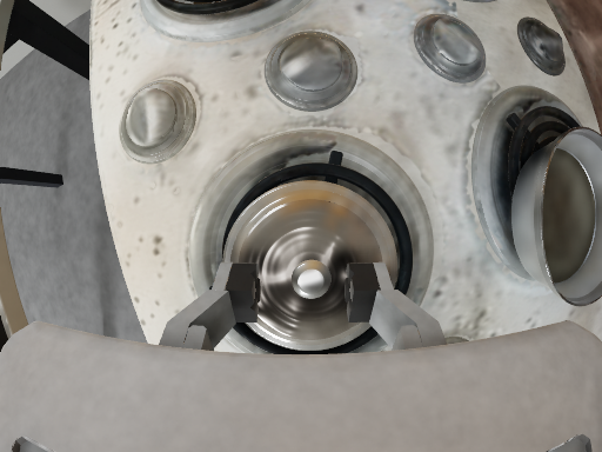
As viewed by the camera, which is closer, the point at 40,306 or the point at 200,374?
the point at 200,374

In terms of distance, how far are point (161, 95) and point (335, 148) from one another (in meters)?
0.098

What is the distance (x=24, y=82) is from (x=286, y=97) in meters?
1.594

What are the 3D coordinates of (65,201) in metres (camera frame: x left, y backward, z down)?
(0.886, -0.878, -0.091)

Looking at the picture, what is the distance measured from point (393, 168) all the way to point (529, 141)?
0.293ft

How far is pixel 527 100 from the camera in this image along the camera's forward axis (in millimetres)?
142

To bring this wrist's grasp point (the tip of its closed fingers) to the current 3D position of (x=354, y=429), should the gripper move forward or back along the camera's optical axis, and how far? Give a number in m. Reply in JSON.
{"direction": "back", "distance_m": 0.068}

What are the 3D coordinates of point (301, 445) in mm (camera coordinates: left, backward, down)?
(0, -49, 44)

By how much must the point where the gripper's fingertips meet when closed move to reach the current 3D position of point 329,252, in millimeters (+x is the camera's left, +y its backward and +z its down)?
(-12, -7, -8)

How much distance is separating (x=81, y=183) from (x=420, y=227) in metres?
1.135

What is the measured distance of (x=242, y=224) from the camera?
0.133m

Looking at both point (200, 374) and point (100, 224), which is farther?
point (100, 224)

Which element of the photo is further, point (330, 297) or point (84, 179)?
point (84, 179)

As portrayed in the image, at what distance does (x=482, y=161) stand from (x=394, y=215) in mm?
66

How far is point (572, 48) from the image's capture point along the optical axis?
14.3 cm

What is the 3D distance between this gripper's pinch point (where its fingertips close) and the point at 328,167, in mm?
50

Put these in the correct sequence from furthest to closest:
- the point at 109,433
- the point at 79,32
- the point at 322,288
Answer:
the point at 79,32, the point at 322,288, the point at 109,433

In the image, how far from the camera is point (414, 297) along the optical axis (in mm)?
146

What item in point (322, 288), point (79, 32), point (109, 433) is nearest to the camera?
point (109, 433)

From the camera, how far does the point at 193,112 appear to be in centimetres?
14.7

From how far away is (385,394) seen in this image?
0.189 feet

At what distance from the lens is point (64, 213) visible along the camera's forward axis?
880 mm

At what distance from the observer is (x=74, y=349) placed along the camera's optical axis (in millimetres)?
62

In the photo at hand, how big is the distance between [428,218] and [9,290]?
0.334 meters

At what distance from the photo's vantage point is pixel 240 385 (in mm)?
60

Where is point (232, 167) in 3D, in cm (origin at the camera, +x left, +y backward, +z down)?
(3.4, -14.4, -2.9)

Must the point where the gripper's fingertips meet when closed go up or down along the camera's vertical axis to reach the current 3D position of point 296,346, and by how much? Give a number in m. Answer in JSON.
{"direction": "down", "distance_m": 0.040}
